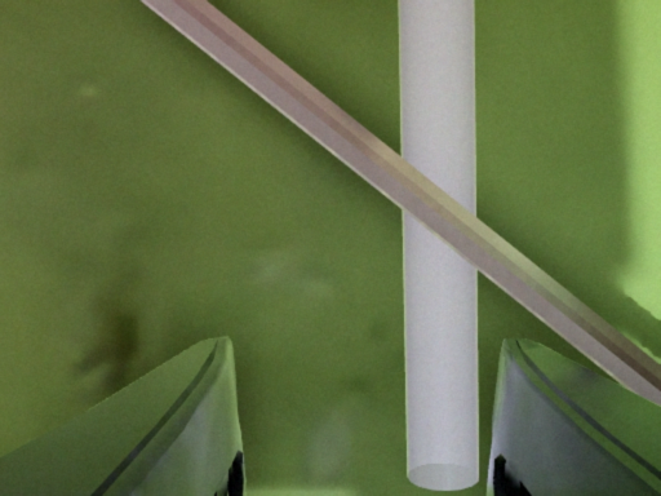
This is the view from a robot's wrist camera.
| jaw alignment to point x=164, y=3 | Left 0.018 m, up 0.039 m. |
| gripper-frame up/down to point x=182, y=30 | Up 0.036 m. |
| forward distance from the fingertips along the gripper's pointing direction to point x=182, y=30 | 0.005 m. |
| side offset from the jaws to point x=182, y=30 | Left 0.016 m. |
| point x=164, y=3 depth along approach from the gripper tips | 0.005 m. |
